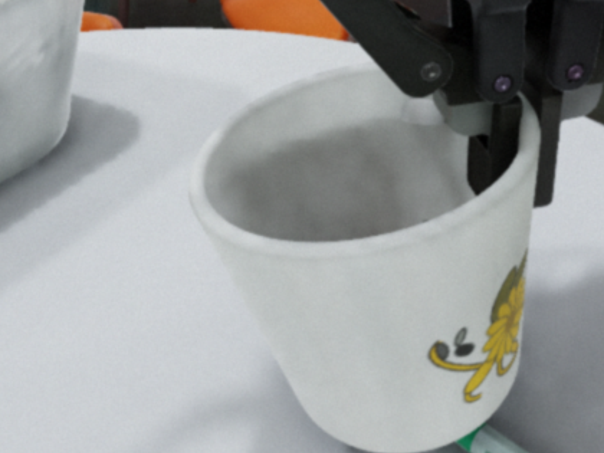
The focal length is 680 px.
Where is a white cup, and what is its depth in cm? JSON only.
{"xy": [407, 242], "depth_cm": 14.5}
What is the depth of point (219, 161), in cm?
19.8
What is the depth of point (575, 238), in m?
0.295
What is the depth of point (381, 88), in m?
0.224
